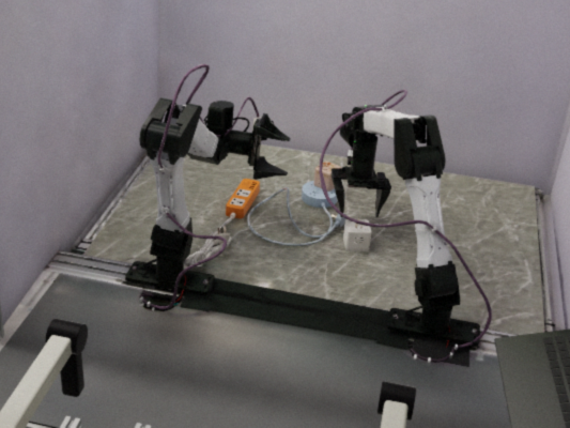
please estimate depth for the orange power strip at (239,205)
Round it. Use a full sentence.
The depth of the orange power strip at (239,205) is 225 centimetres.
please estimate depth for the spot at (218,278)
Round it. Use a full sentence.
The depth of the spot at (218,278) is 202 centimetres.
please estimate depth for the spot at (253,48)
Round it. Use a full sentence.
The depth of the spot at (253,48) is 248 centimetres.
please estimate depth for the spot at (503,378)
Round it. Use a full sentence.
The depth of the spot at (503,378) is 137 centimetres.
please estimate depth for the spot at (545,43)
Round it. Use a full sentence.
The depth of the spot at (545,43) is 230 centimetres.
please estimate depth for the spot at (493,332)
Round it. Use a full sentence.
The depth of the spot at (493,332) is 193 centimetres.
